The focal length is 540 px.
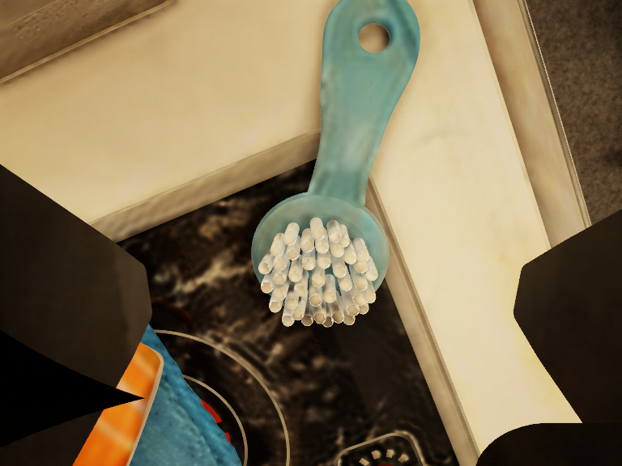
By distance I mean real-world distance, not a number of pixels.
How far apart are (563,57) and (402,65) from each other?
0.756 m

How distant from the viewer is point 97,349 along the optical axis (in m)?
0.083

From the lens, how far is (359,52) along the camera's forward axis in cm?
15.7

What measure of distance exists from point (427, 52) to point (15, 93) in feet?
0.417

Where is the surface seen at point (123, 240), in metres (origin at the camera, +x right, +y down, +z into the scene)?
(-0.060, 0.002, 0.175)

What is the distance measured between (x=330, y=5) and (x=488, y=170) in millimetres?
69

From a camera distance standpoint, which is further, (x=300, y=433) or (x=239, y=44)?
(x=300, y=433)

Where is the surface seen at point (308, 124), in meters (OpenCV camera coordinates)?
(-0.001, -0.034, 0.168)

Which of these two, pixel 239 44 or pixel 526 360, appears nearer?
pixel 239 44

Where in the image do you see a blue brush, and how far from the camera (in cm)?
(347, 250), 14.9 cm

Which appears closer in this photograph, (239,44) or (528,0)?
(239,44)

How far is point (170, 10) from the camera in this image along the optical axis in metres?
0.161

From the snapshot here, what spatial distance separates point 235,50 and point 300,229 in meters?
0.058

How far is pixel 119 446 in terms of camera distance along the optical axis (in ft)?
0.503

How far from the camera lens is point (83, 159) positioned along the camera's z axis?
0.568ft

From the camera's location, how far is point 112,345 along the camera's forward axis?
0.291 ft

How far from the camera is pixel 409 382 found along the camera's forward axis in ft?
0.598

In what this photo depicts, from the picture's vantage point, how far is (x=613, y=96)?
31.80 inches
